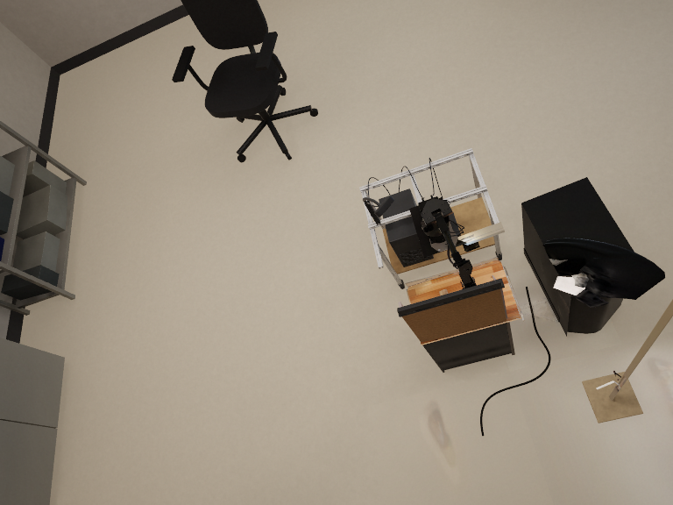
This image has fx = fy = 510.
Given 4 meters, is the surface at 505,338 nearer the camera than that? yes
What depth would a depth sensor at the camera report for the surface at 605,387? 2.21 meters
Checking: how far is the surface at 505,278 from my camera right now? 2.03 meters
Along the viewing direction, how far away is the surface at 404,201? 2.42 meters
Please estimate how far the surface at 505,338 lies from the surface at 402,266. 0.66 meters
